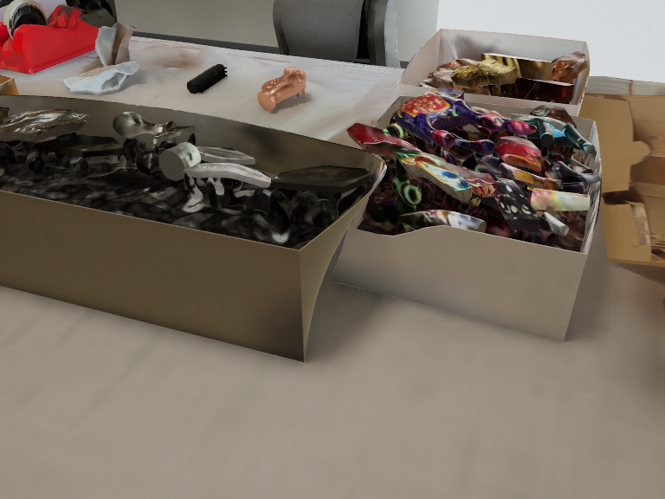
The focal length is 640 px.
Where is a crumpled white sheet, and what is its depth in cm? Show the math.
Position in the image: (98, 76)
Edges: (88, 92), (133, 26)
Span in pixels = √((133 - 88)² + (92 - 26)²) = 80 px
Actual span ≈ 13.8 cm
Distance = focal length · actual span / span in pixels = 640 · 13.8 / 80 = 110.4 cm
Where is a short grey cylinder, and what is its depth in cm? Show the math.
Position in the image: (176, 165)
Edges: (161, 170), (199, 152)
Span in pixels = √((199 - 161)² + (170 - 152)²) = 42 px
Actual span ≈ 4.1 cm
Distance = focal length · actual span / span in pixels = 640 · 4.1 / 42 = 62.5 cm
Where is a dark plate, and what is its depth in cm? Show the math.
Position in the image: (339, 176)
Edges: (278, 175), (367, 181)
Span in pixels = √((367 - 278)² + (181 - 175)²) = 89 px
Actual span ≈ 8.8 cm
Distance = focal length · actual span / span in pixels = 640 · 8.8 / 89 = 63.3 cm
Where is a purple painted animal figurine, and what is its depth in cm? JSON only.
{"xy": [446, 107], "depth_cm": 69.8}
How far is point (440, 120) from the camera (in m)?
0.68
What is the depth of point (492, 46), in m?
1.04
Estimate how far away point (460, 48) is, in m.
1.05
